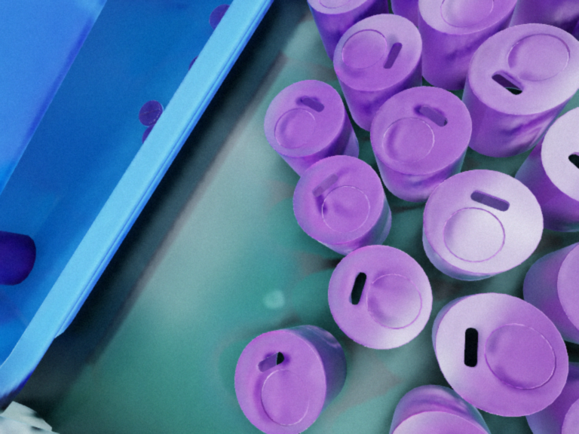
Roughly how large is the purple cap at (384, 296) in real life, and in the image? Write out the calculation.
True span ≈ 2.7 cm
Edge pixels: (328, 296), (432, 296)
Span in the image = 432 - 328 = 104 px
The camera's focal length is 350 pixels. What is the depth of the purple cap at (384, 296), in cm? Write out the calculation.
Depth = focal length × true span / span in the image = 350 × 2.7 / 104 = 9.1 cm
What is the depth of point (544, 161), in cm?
8.9
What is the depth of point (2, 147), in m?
0.114
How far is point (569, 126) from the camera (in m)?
0.088
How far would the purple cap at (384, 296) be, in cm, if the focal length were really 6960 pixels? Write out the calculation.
Depth = focal length × true span / span in the image = 6960 × 2.7 / 104 = 180.7 cm
